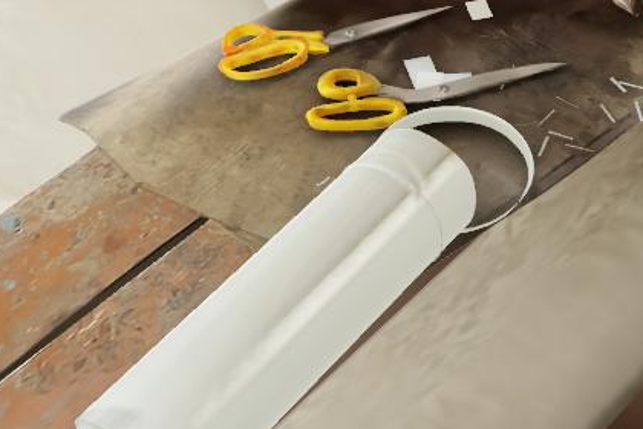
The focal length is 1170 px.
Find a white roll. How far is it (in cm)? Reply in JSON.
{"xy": [273, 316], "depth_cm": 83.9}
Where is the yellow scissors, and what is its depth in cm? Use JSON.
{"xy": [392, 100], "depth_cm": 112.4}
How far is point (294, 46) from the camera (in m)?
1.175
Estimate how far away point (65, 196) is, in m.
1.061
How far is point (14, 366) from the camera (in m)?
0.951
